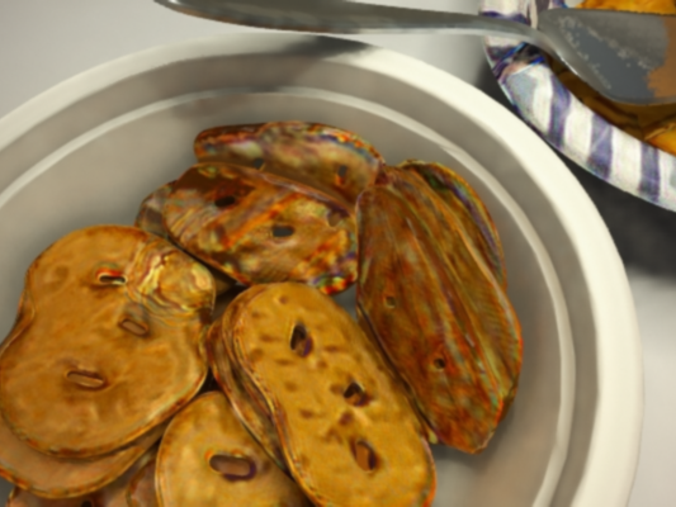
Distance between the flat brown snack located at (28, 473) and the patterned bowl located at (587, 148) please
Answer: approx. 14.7 cm
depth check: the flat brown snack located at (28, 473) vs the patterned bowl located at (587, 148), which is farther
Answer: the patterned bowl
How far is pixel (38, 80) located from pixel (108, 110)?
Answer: approx. 10.3 cm
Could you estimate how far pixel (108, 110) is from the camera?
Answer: approx. 16.6 cm
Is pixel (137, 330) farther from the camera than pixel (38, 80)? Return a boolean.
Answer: false
